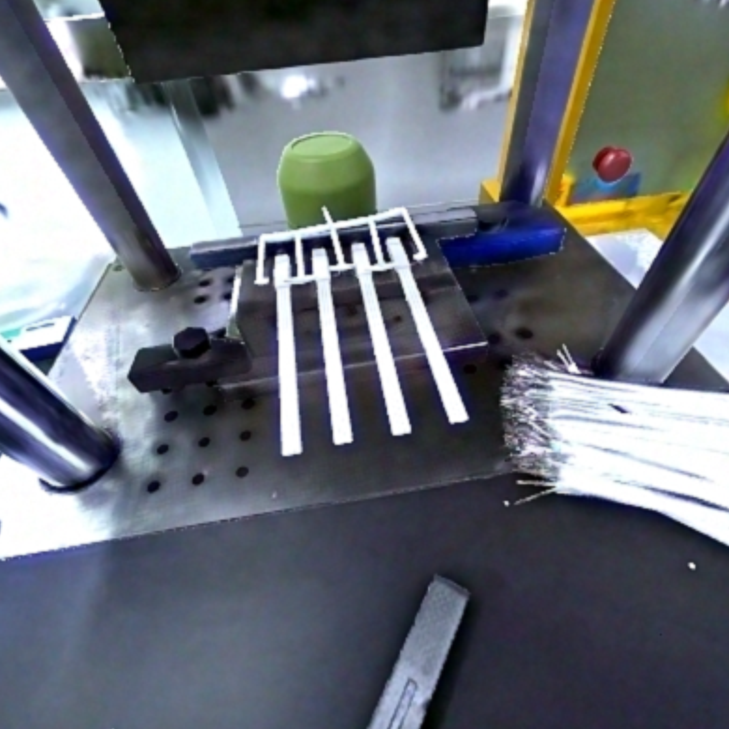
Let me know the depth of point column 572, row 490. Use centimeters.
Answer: 18.9
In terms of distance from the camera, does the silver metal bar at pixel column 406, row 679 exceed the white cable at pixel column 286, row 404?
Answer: No.
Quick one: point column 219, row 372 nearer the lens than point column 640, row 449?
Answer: No.
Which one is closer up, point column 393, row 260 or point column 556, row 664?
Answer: point column 556, row 664
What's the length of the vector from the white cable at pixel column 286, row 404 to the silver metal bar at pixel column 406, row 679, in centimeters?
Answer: 12.6
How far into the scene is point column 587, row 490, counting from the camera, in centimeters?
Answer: 18.7
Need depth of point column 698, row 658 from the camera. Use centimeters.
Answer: 14.2
